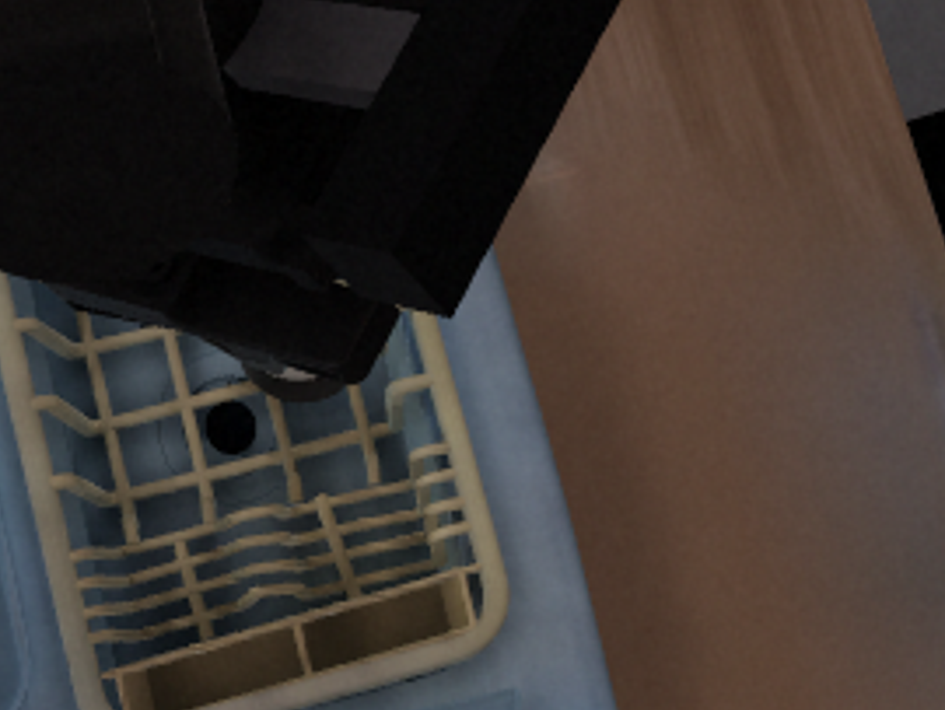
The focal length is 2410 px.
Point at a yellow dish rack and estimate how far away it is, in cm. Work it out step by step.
Position in the image: (386, 634)
Edge pixels: (35, 511), (461, 413)
Size in the image = sqrt((461 - 35)^2 + (511 - 413)^2) = 437 px
Actual size: about 13.0 cm
Depth = focal length * actual size / size in the image = 2410 * 13.0 / 437 = 71.7 cm
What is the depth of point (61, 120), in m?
0.44
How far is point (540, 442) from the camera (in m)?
0.73
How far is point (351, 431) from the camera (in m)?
0.78
